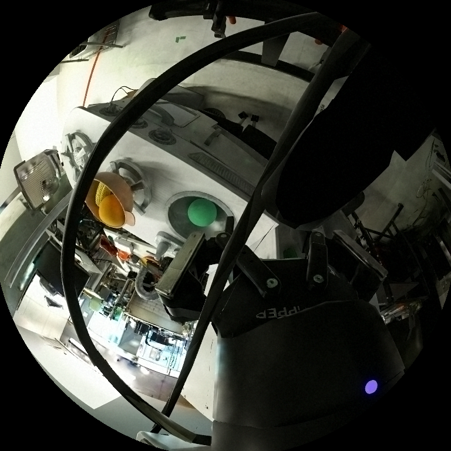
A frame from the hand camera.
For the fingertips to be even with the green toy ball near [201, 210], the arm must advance 14.9 cm.
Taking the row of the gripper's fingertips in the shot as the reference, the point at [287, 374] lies below it.
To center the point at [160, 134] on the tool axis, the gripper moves 16.8 cm to the left and 11.1 cm up.
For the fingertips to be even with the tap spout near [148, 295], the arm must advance 4.5 cm.
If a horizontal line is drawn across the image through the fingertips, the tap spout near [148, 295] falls below it.
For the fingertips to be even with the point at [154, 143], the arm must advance 11.1 cm.
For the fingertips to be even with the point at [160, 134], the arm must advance 14.3 cm.
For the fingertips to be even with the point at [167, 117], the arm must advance 20.9 cm.
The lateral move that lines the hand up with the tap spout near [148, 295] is 21.5 cm to the left.
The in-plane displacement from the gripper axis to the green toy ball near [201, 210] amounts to 9.4 cm to the left and 4.8 cm down.
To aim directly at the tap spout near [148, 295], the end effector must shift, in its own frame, down.
